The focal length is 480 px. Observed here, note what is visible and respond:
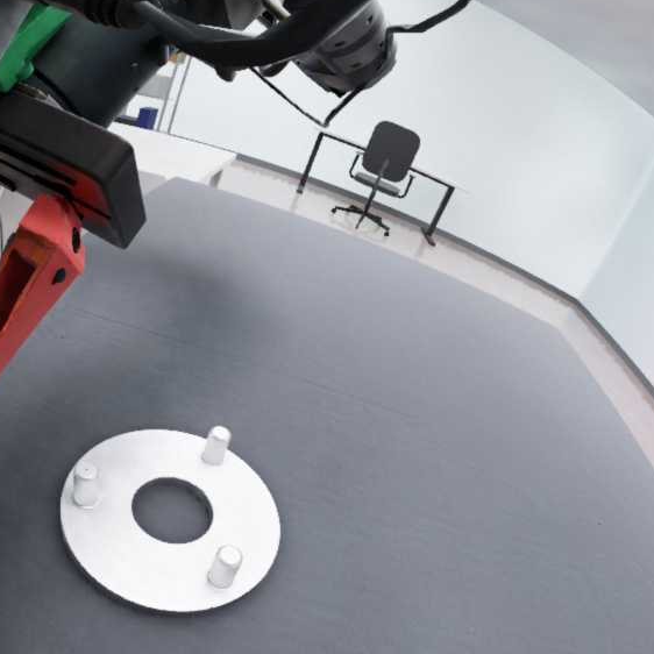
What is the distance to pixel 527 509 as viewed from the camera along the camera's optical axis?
40.8 centimetres

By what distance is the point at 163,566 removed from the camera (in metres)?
0.23

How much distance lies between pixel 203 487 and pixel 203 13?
0.852 ft

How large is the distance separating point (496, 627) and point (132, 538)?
25.2 cm

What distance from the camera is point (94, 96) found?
12.1 centimetres

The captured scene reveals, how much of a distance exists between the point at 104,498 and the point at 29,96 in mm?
227

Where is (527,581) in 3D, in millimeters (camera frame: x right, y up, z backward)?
(165, -197, -326)

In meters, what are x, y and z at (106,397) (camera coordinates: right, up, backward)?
(-0.165, -0.049, -0.333)

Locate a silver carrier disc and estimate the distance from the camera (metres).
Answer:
[101, 480], 0.260 metres

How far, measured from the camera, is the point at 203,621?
0.21 m

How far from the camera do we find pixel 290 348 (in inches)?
19.30

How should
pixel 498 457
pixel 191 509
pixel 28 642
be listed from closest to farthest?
pixel 28 642, pixel 191 509, pixel 498 457

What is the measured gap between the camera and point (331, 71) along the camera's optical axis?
1.149 ft

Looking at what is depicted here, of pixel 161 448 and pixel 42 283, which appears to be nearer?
pixel 42 283

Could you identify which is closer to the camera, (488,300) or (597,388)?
(597,388)

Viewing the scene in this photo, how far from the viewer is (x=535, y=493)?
0.43 meters

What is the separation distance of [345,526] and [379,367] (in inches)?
9.40

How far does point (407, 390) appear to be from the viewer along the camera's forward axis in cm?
50.8
